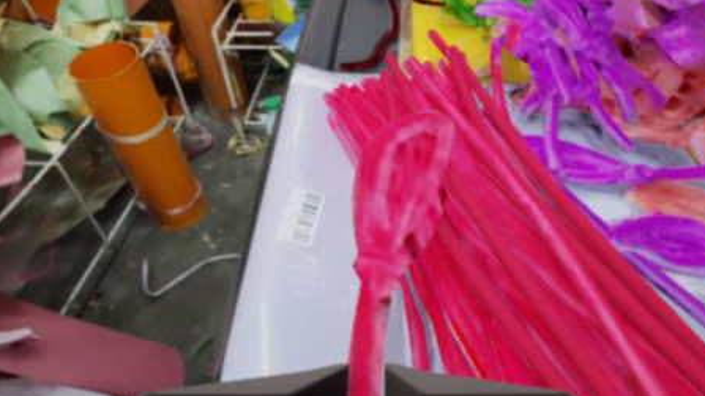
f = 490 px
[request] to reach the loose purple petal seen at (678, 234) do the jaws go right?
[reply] yes
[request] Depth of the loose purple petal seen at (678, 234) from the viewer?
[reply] Looks like 26 cm.
